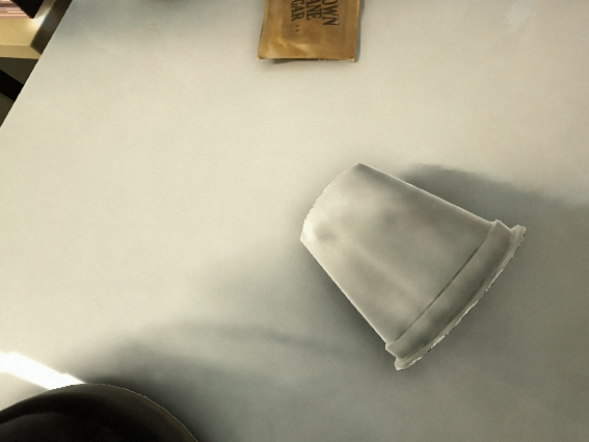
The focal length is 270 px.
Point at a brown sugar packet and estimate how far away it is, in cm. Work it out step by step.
Position in the image: (302, 4)
Opposite edges: (264, 12), (358, 14)
Size in pixels = √((358 − 264)² + (14 − 12)²) = 94 px
Physical size ≈ 5.0 cm
Depth = focal length × physical size ÷ size in pixels = 270 × 5.0 ÷ 94 = 14.4 cm
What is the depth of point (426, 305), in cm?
6.0
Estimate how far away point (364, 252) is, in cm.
7.0
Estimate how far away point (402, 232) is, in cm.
6.7
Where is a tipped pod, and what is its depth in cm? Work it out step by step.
Position in the image: (426, 254)
Opposite edges: (338, 175), (471, 308)
Size in pixels = √((471 − 338)² + (308 − 175)²) = 188 px
Physical size ≈ 4.5 cm
Depth = focal length × physical size ÷ size in pixels = 270 × 4.5 ÷ 188 = 6.5 cm
